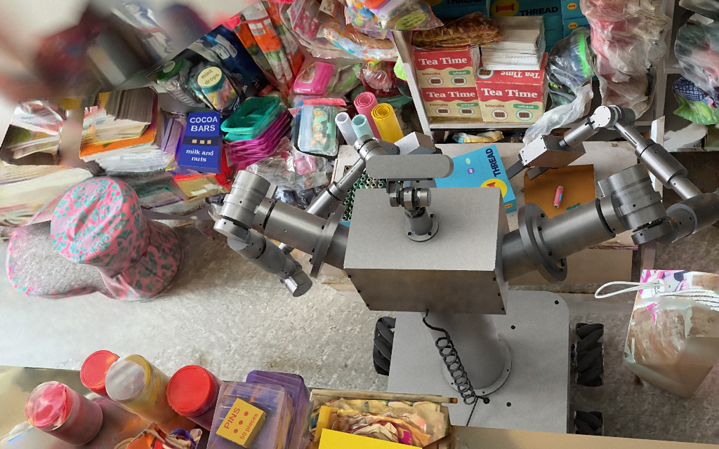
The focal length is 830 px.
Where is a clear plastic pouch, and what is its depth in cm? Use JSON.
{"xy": [319, 138], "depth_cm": 252.4}
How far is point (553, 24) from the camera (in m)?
2.11
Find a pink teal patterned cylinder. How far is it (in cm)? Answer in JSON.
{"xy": [114, 219], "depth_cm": 274.3}
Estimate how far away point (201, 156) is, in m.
2.64
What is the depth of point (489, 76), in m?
2.17
